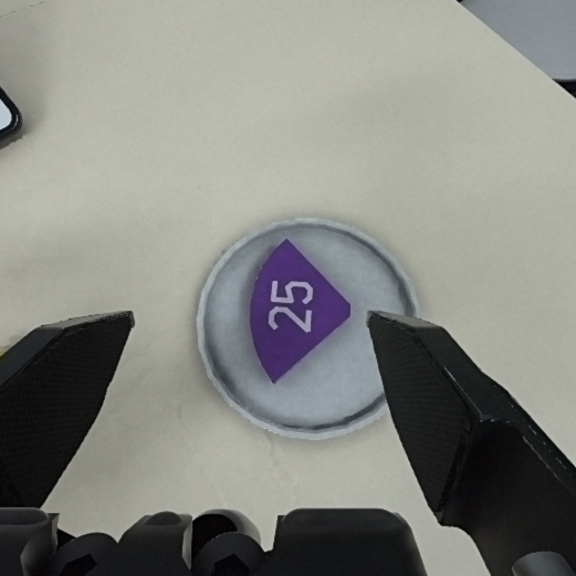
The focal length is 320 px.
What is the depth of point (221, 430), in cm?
15.9
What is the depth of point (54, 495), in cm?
15.2
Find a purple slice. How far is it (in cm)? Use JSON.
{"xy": [279, 311], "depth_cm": 15.9}
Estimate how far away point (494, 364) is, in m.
0.163
